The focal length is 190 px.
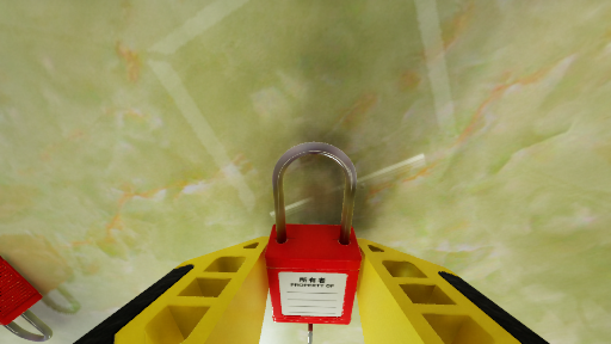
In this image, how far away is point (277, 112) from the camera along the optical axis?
7.8 cm

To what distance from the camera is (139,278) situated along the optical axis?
13.1 cm

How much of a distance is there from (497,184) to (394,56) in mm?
75

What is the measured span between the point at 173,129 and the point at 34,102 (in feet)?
0.202

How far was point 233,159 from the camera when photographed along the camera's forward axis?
0.088m

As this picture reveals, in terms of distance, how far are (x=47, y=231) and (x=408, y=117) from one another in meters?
0.215

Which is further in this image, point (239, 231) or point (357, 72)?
point (239, 231)

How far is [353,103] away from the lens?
74mm

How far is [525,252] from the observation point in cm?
10.0

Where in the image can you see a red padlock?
(319, 284)

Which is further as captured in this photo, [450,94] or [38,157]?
[38,157]

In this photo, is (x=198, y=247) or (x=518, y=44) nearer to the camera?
(x=518, y=44)

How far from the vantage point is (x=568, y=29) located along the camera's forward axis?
0.200 feet

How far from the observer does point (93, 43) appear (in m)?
0.071

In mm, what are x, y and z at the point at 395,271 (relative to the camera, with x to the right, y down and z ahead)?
(34, 37, 70)

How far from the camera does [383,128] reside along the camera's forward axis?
0.078m

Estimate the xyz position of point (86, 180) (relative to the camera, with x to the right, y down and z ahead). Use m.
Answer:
(-0.115, 0.005, 0.098)

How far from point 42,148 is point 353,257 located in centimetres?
15.5
